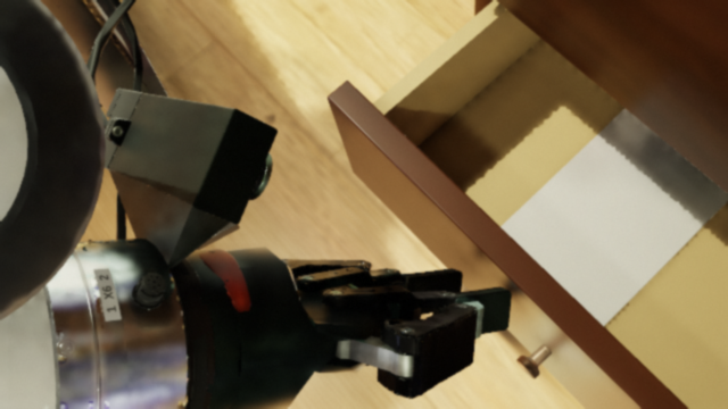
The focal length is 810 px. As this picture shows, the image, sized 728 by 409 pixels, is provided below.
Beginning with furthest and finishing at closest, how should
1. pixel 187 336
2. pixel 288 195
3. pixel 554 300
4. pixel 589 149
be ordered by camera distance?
pixel 288 195 → pixel 589 149 → pixel 554 300 → pixel 187 336

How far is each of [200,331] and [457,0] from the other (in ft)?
3.62

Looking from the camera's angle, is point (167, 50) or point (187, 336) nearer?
point (187, 336)

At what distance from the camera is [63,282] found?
28.7 cm

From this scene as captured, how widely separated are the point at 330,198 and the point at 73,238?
1.02 metres

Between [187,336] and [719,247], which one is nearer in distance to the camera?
[187,336]

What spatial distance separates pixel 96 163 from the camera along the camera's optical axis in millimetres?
211

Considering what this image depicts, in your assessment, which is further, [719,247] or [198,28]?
[198,28]

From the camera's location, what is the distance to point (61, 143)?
7.53 inches

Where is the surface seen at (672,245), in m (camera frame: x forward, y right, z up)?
(0.484, 0.185, -0.025)

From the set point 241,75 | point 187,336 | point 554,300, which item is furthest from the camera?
point 241,75

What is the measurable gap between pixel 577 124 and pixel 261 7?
94.3cm

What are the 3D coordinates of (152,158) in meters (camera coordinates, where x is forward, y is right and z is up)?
(0.318, -0.083, 0.018)

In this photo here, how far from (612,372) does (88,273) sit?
23.5cm

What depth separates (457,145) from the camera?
525mm

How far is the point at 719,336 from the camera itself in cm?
46.4

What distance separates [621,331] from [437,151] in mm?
159

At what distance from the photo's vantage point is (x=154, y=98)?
0.34 metres

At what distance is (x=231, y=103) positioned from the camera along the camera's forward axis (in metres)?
1.31

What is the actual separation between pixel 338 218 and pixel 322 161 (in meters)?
0.10

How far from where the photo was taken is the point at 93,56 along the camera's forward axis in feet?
1.37

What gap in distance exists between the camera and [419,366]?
0.33 m

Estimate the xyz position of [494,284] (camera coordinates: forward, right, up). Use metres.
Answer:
(0.432, 0.070, -0.043)
